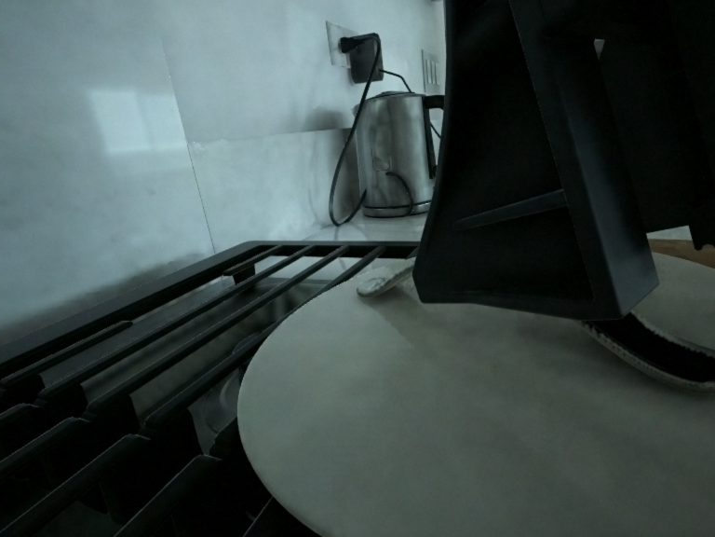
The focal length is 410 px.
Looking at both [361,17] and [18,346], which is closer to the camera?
[18,346]

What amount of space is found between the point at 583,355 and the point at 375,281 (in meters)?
0.113

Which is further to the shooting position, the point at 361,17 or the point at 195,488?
the point at 361,17

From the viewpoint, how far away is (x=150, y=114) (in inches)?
15.24

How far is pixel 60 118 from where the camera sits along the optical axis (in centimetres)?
32.2

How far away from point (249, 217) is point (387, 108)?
0.277 metres

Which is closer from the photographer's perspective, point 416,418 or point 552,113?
point 552,113

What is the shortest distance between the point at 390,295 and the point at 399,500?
0.392ft

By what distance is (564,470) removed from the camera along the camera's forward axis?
0.299 ft

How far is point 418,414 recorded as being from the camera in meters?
0.119

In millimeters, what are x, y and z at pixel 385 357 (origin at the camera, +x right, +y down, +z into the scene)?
(11, 34, 152)

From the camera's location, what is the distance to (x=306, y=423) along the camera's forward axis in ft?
0.419

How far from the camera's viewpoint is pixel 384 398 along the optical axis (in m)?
0.130

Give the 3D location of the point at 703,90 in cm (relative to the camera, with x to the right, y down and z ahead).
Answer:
(5.9, -3.0, 6.6)

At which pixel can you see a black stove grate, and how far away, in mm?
(178, 431), 164 mm

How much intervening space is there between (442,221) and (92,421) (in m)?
0.161

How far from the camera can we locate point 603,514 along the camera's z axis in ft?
0.262

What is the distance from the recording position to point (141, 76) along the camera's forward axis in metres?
0.378
